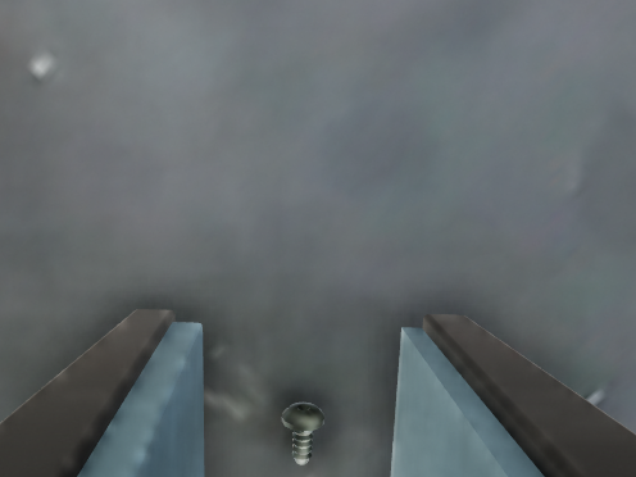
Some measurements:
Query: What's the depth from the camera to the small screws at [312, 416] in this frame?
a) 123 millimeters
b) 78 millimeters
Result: b)
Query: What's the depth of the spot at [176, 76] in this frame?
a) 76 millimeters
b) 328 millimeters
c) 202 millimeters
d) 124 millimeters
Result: a)
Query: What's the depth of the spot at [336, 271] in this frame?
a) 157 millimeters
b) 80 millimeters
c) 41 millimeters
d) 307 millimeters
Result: b)
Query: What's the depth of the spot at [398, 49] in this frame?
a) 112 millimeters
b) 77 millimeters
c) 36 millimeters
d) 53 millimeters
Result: b)
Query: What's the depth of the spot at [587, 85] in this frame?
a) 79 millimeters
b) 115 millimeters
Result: a)
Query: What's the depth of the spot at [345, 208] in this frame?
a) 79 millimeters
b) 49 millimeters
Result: a)
